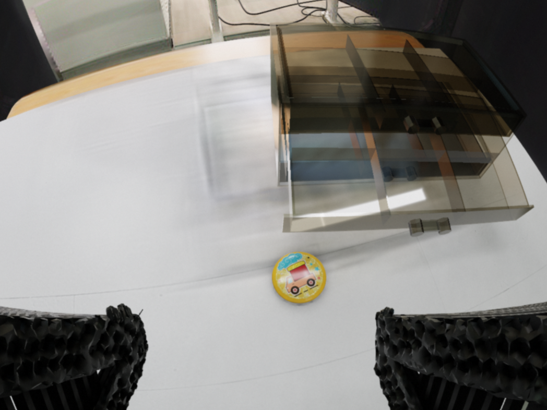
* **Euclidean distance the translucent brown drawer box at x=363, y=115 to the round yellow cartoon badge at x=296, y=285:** 13.7 centimetres
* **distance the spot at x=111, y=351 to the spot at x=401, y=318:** 7.3 centimetres
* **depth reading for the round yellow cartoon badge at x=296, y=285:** 22.8 centimetres
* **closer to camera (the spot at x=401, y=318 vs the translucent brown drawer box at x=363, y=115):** the spot at x=401, y=318
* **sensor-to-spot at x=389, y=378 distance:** 7.1 centimetres
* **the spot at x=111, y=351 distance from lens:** 6.2 centimetres
